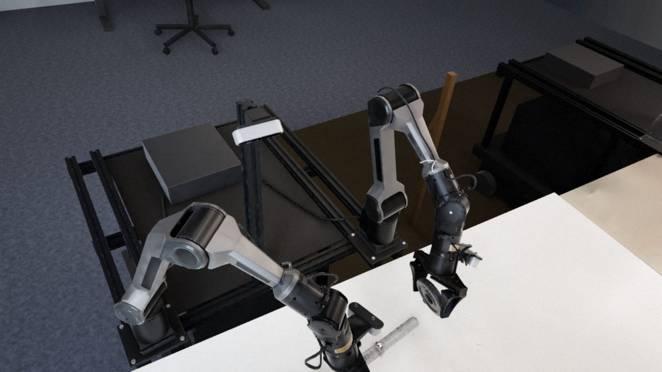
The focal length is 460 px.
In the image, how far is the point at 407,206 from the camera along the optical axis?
2.440 meters

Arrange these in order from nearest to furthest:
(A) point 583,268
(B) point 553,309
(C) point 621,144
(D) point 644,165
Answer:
(B) point 553,309
(A) point 583,268
(D) point 644,165
(C) point 621,144

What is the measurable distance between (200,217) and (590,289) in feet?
3.369

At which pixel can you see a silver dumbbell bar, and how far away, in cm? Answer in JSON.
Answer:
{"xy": [394, 338], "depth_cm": 96.5}

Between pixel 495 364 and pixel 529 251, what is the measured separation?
38.5cm

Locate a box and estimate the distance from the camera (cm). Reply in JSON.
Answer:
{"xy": [191, 166], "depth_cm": 137.9}

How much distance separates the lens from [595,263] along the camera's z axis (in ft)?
4.138

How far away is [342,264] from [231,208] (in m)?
0.891

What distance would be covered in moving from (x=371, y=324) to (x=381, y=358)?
0.199 m

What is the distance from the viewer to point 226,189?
1414 mm

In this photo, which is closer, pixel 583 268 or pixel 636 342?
pixel 636 342

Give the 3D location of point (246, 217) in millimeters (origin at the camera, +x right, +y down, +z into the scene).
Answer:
(-188, 71, 1024)

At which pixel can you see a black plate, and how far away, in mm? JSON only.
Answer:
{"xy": [433, 293], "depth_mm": 984}

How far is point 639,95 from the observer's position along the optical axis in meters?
2.043

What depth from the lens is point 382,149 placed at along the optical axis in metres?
1.035

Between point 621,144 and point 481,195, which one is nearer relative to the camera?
point 621,144

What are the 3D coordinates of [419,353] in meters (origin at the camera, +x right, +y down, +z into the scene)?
(0.198, 0.377, 1.029)

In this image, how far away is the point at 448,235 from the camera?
94.2cm

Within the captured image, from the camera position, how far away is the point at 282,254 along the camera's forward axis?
1.235 meters

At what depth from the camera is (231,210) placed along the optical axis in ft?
4.422
